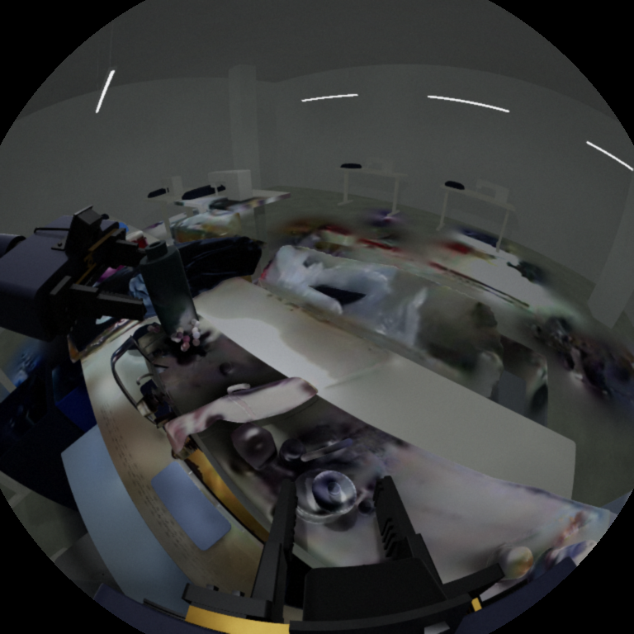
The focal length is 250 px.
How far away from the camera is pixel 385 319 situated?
0.706 metres

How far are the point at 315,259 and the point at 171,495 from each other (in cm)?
88.4

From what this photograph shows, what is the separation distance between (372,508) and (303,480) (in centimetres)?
4.3

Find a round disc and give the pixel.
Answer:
(336, 498)

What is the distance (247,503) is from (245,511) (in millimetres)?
235

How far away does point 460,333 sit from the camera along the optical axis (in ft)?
2.080

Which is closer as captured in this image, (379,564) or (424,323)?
(379,564)

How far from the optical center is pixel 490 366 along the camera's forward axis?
0.534 meters

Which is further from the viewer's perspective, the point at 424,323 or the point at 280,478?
the point at 424,323

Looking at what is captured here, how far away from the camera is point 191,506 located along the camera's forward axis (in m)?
0.264

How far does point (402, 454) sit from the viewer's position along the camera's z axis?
13.1 centimetres

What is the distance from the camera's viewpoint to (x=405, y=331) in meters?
0.672

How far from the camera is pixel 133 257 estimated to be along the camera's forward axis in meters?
0.194

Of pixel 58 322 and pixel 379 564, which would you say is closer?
pixel 379 564

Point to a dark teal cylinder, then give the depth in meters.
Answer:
[185,319], 0.190 meters

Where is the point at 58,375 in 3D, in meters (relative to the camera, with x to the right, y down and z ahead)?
(-1.159, 0.261, 0.654)

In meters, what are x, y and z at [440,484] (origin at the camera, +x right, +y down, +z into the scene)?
(0.074, 0.100, 0.113)

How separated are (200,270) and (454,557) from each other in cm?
88.2

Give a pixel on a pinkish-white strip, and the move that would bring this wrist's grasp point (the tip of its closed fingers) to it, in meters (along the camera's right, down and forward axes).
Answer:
[276, 397], offset (-0.036, -0.030, 0.058)

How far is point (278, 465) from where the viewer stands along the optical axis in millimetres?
129
